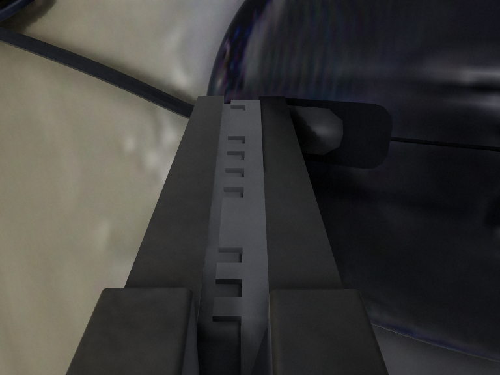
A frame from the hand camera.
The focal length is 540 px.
In the plane perpendicular to the gripper's axis, the tool must move to align with the spot at pixel x=293, y=83 by 8 millimetres right and 6 millimetres up.
The left/right gap between the gripper fingers and the spot at pixel x=88, y=49 measures 34 millimetres left.
The gripper's vertical error to the spot at pixel x=243, y=0, expressed in its own frame, is 11 millimetres up.
